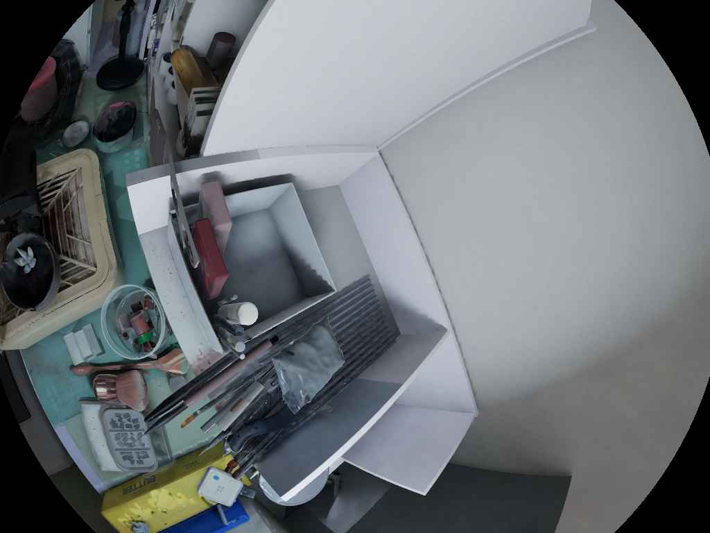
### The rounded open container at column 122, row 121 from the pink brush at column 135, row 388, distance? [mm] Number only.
428

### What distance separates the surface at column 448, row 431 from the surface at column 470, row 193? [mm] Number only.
257

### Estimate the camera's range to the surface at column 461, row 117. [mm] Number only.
178

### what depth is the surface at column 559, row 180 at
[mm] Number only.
143

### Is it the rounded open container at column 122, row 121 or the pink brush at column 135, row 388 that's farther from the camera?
rounded open container

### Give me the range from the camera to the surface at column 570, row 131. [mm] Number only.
123

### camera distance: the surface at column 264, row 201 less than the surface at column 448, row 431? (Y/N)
Y.

